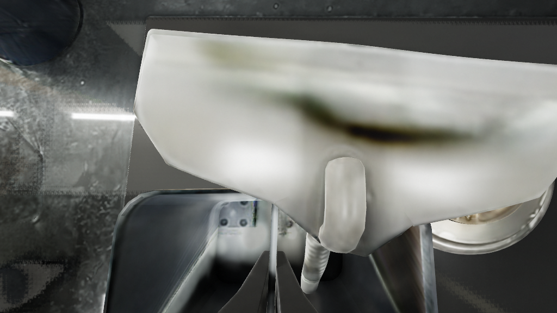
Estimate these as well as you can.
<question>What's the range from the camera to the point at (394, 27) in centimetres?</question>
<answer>That's 24.4 centimeters.</answer>
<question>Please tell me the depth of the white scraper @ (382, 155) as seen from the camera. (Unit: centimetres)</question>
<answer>Depth: 7.3 centimeters.</answer>
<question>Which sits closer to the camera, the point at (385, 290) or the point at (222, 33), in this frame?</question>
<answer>It looks like the point at (385, 290) is nearer.</answer>
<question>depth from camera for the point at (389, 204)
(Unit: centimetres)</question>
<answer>Estimated at 7.4 centimeters.</answer>
